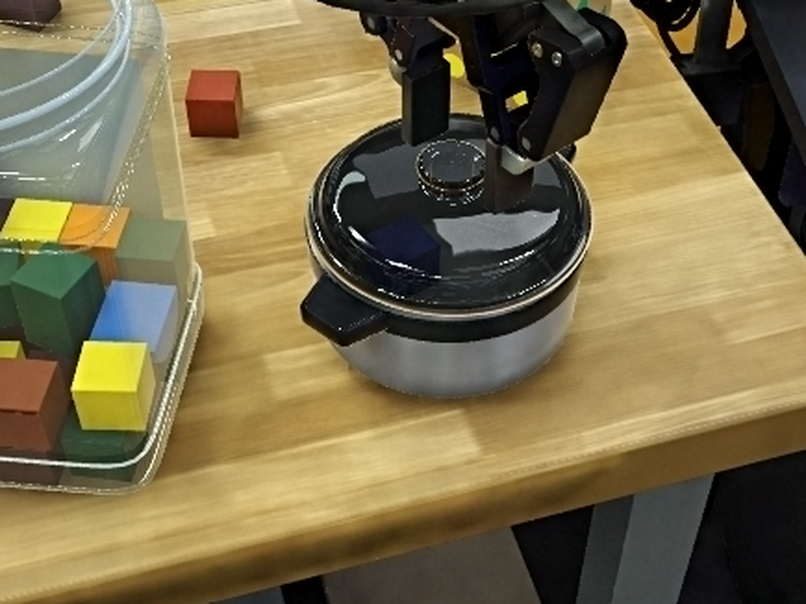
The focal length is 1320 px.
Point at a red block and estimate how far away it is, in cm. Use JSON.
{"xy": [215, 108], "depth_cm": 68.1}
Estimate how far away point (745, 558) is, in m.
1.400
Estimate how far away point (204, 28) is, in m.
0.762
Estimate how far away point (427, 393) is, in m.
0.578
